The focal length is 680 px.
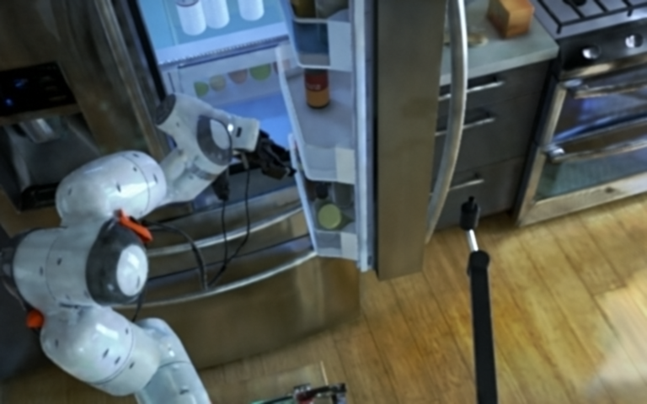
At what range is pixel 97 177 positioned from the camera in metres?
0.982

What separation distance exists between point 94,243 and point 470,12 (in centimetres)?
158.3

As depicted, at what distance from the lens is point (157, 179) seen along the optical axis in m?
1.076

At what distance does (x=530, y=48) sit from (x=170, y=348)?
4.605 feet

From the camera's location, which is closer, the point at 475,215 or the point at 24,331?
the point at 475,215

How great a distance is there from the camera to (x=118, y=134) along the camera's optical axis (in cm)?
149.3

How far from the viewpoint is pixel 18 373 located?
2327mm

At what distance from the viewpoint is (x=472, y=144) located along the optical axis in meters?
2.293

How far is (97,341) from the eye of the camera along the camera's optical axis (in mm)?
962

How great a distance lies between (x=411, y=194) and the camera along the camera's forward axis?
1.362 meters

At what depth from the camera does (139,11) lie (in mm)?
1416

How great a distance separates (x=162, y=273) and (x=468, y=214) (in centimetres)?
110.2

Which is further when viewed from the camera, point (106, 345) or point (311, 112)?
point (311, 112)

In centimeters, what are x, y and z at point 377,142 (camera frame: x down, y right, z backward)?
(-10.9, 10.0, -125.9)

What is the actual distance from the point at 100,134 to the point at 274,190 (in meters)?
0.494

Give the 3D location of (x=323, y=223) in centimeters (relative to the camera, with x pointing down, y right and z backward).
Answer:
(4.6, 0.1, -147.7)

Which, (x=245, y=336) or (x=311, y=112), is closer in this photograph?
(x=311, y=112)
